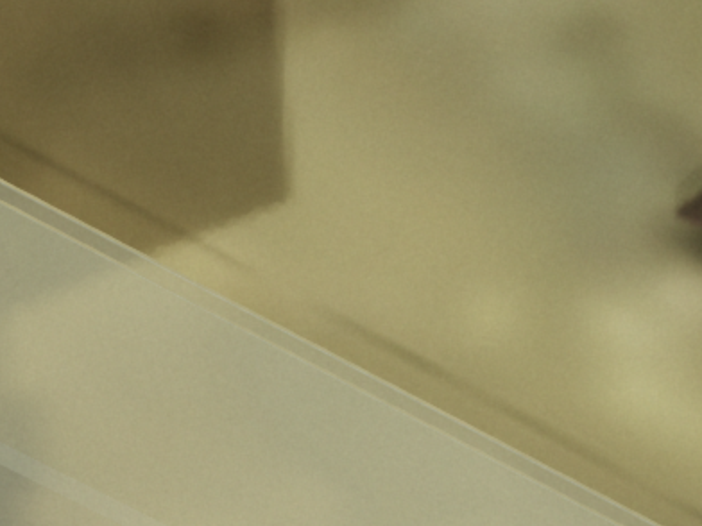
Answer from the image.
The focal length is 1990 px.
1. What depth would a depth sensor at the camera report for point (124, 145) (cm)? Return JSON.
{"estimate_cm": 13.8}
2. How far is point (269, 169) from me, looking through this camera (cm)? Return JSON.
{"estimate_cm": 13.9}
3. Give an estimate of the distance between point (543, 179) and point (663, 50). I need it in cm. Return JSON.
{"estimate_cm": 1.2}
4. So how far away from us is point (511, 92) in this picture (cm)? Return JSON.
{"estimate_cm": 13.7}
5. Is the camera more than 30 cm away from point (543, 179)? Return JSON.
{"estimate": false}
6. Depth to point (561, 453), please. I need it in cm. Return JSON.
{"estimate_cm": 14.7}
